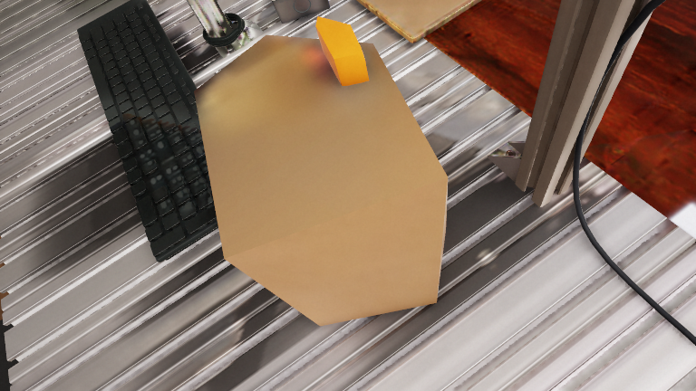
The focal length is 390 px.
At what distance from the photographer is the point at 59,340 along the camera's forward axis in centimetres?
36.9

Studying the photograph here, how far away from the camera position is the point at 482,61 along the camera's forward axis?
426mm

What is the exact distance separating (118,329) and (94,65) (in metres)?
0.375

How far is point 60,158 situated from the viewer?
1.608ft

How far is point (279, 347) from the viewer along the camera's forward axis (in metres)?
0.325

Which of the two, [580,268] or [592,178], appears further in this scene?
[592,178]

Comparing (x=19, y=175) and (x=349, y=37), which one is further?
(x=19, y=175)

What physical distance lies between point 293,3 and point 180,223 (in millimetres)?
316

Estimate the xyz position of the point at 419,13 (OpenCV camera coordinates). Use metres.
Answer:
(0.086, -0.220, 0.469)

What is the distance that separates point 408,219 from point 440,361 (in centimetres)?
15.6

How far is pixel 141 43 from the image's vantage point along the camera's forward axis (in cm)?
53.8

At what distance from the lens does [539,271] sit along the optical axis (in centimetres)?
31.3

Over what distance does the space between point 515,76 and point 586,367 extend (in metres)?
0.279

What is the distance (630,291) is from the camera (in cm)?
29.4

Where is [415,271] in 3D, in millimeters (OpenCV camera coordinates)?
(44, 50, 254)

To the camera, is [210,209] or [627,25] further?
[210,209]

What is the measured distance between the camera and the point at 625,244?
309 mm
